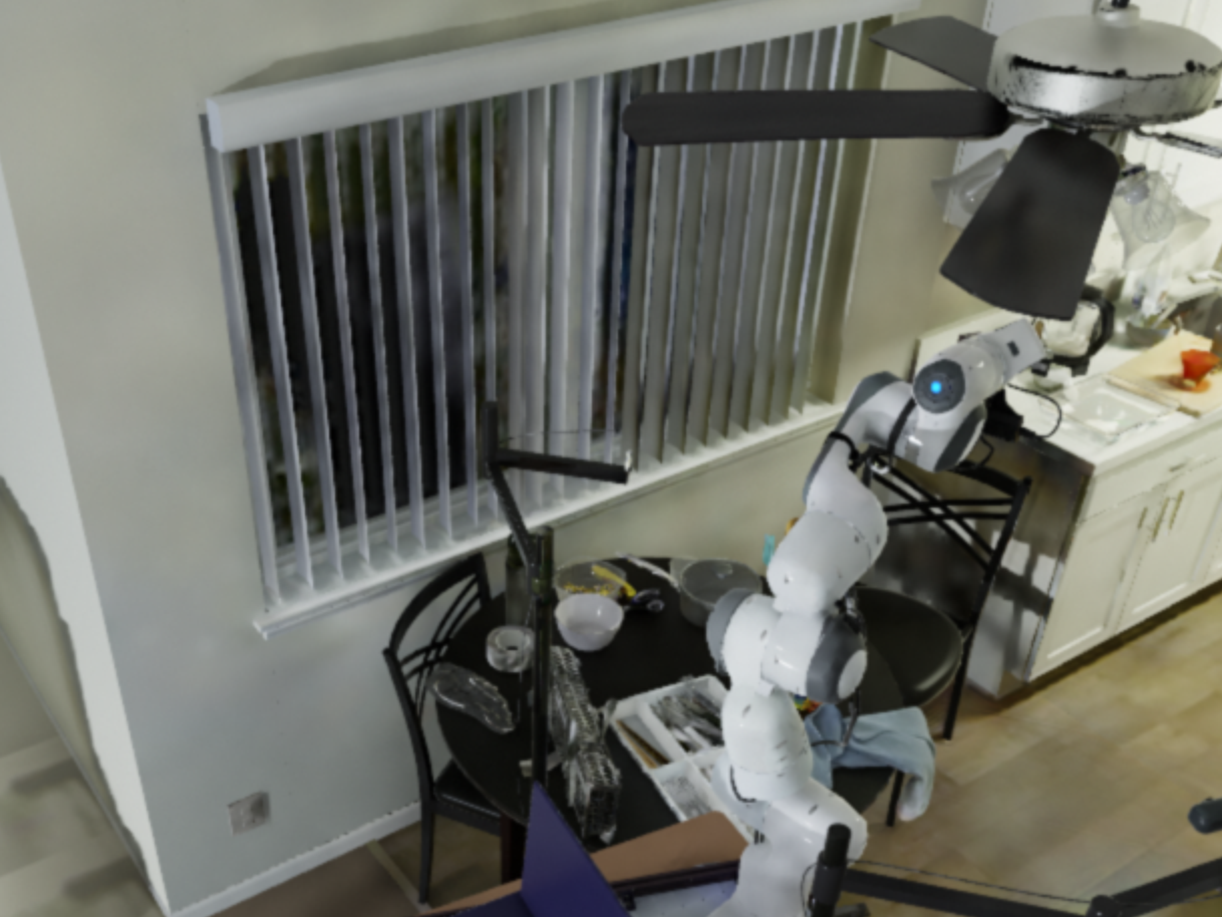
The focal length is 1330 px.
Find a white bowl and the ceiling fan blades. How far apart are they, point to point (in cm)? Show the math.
White bowl: pixel (590, 615), depth ≈ 326.0 cm
Ceiling fan blades: pixel (733, 121), depth ≈ 194.1 cm
Offset in the image plane ≈ 72.5 cm
Depth offset = 326.0 − 194.1 = 131.9 cm
Distance = √(offset in the image plane² + depth offset²) = √(72.5² + 131.9²) = 150.5 cm
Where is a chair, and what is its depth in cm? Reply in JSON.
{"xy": [936, 645], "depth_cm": 360.7}
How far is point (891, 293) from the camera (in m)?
3.73
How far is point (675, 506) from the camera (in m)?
3.69
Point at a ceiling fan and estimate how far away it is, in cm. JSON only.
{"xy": [1152, 77], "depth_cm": 170.1}
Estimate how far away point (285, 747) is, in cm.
334.8
